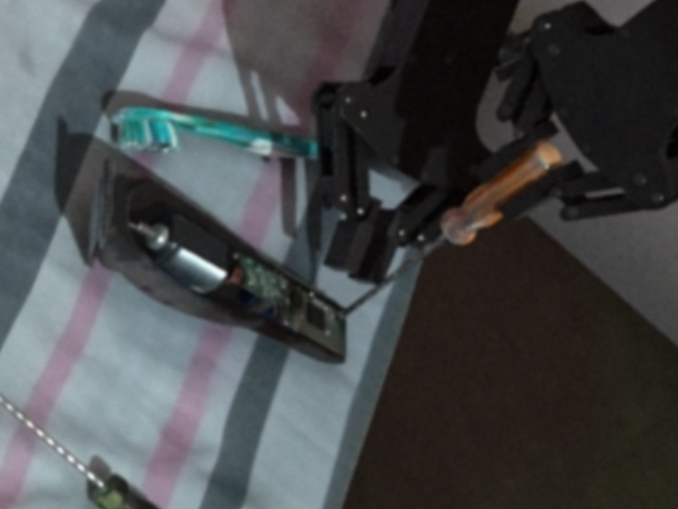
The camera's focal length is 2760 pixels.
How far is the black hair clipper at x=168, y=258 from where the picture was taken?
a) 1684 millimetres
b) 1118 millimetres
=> b
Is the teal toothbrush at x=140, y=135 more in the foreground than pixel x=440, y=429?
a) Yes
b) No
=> a
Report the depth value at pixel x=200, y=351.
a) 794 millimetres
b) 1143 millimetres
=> b
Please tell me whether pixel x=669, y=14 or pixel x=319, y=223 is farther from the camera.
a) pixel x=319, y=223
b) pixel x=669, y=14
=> a
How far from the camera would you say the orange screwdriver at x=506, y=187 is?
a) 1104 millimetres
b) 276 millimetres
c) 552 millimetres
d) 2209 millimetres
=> a
